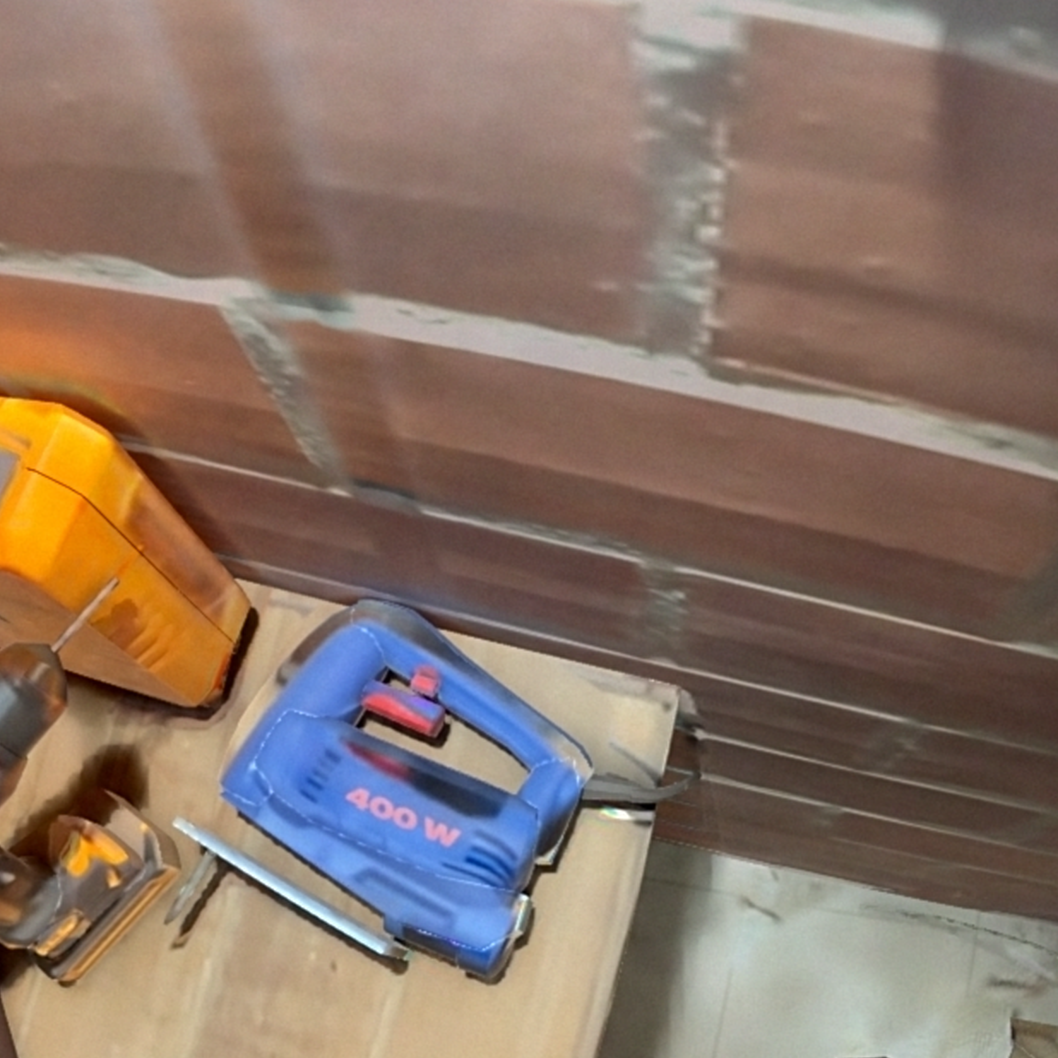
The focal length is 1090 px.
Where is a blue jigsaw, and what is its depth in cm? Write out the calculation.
Pixel: (379, 829)
Edges: (339, 881), (499, 681)
Size in the image = sqrt((499 - 339)**2 + (881 - 681)**2) = 256 px
Physical size ~ 14.6 cm
Depth = focal length * physical size / size in the image = 1090 * 14.6 / 256 = 62.2 cm
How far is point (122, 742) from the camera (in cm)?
67.1
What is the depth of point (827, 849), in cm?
110.2
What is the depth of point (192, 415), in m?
0.467
